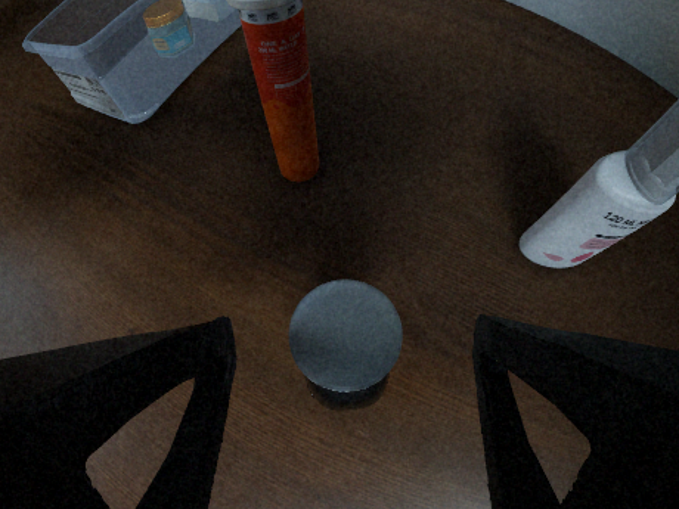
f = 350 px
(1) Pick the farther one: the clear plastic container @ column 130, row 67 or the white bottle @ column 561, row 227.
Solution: the clear plastic container
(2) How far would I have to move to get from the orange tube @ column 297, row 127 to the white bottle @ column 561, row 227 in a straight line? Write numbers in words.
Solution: one hundred fifty-three millimetres
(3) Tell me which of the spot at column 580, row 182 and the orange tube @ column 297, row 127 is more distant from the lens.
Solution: the orange tube @ column 297, row 127
